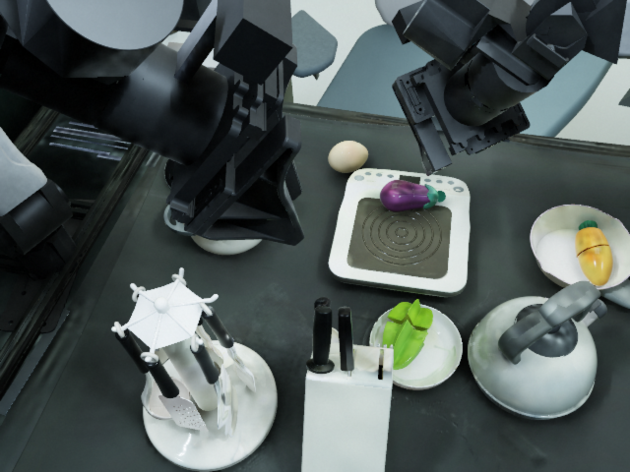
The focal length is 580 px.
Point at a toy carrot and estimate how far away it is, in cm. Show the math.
Location: (591, 265)
Endpoints: (592, 247), (602, 286)
Span in pixels = √((602 − 592)² + (286 − 247)²) = 40 px
Real span ≈ 4.4 cm
Depth = focal length × real span / span in pixels = 580 × 4.4 / 40 = 63.8 cm
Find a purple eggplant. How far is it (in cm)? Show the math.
Location: (399, 198)
Endpoints: (379, 196), (445, 196)
Span in pixels = 445 − 379 = 66 px
Real span ≈ 8.1 cm
Depth = focal length × real span / span in pixels = 580 × 8.1 / 66 = 71.2 cm
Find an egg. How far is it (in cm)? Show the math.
Location: (348, 151)
Endpoints: (334, 169), (360, 143)
Span in pixels = √((360 − 334)² + (169 − 143)²) = 37 px
Real span ≈ 4.9 cm
Depth = focal length × real span / span in pixels = 580 × 4.9 / 37 = 76.8 cm
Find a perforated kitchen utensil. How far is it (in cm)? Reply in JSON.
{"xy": [168, 401], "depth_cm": 50.8}
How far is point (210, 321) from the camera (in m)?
0.459
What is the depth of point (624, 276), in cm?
64.8
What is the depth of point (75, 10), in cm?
21.5
